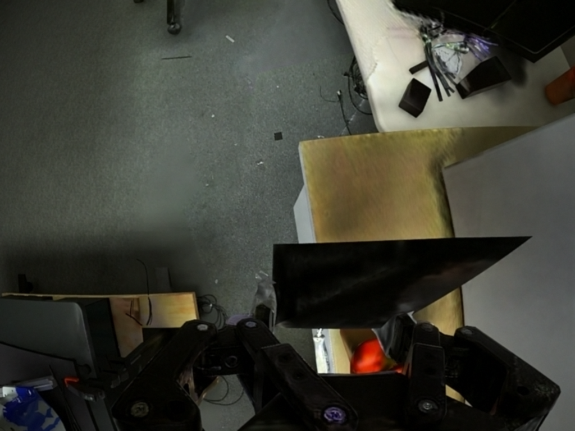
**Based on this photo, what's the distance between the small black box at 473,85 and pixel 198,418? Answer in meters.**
0.679 meters

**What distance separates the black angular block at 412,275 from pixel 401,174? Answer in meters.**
0.274 meters

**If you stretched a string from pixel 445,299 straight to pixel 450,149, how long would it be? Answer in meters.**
0.198 meters

